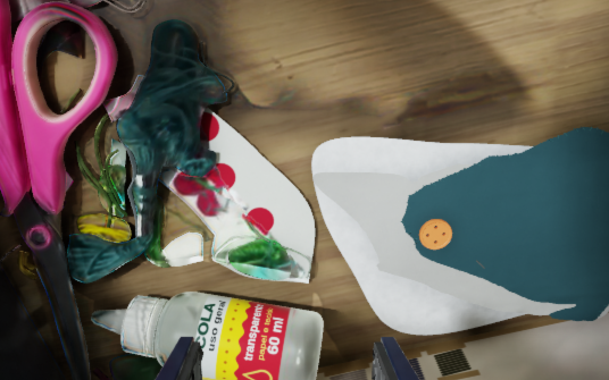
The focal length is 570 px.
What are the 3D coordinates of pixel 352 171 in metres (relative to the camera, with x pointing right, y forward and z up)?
(0.021, 0.242, 0.008)

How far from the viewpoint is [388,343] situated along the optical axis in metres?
0.152

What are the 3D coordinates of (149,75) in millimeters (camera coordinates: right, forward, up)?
(-62, 225, 46)

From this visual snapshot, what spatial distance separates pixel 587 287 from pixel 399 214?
3.67 inches

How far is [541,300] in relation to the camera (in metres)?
0.258

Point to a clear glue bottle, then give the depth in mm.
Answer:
[235,349], 231 mm

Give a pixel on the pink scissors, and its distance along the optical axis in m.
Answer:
[36,133], 0.222 m

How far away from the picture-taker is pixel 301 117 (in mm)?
238

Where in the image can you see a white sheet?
[473, 266]

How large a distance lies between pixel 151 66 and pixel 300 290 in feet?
0.394

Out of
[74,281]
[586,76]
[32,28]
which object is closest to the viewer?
[32,28]

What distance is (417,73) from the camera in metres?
0.234

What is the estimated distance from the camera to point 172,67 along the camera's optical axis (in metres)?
0.222

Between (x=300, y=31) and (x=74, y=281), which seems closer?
(x=300, y=31)

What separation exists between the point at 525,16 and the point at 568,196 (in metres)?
0.076

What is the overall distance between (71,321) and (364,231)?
140 mm

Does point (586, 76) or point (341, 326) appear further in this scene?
point (341, 326)

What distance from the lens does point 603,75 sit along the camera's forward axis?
0.237 m

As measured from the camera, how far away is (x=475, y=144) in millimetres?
240

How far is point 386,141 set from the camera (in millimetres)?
238
